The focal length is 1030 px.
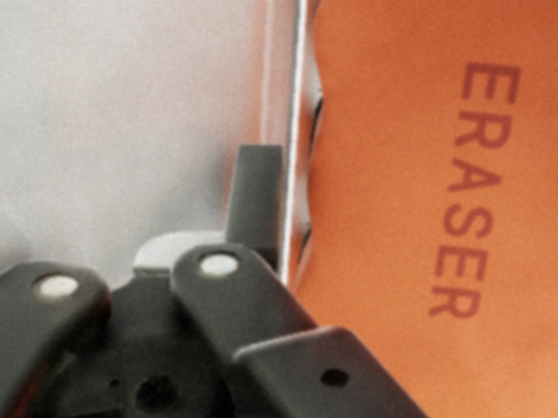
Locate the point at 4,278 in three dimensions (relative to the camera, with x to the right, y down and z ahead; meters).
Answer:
(-0.032, 0.008, 0.119)

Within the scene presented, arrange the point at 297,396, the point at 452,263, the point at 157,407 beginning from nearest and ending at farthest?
the point at 297,396, the point at 157,407, the point at 452,263

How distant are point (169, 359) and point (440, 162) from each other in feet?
0.211

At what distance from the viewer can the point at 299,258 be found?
0.637 ft

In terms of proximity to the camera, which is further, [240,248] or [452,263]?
[452,263]

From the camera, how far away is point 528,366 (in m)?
0.181

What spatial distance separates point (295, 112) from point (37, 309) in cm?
7.6

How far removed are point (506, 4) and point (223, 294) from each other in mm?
67

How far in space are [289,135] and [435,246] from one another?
0.108 ft

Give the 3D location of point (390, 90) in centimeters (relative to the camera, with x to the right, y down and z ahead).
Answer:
(1.7, -1.9, 16.0)

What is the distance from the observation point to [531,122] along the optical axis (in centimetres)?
16.0

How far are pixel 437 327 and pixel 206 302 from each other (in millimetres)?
74

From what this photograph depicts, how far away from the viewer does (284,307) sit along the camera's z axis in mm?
115

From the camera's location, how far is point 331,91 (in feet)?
0.530

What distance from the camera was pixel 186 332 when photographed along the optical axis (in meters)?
0.120

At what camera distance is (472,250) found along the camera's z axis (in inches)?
6.75

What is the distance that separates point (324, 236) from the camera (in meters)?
0.173

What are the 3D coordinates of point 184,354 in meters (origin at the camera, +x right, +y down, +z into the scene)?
(-0.011, 0.017, 0.121)

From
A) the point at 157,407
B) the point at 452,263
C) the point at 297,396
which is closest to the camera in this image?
the point at 297,396

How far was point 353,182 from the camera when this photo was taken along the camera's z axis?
16.8 centimetres

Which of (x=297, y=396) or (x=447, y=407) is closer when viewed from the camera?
(x=297, y=396)
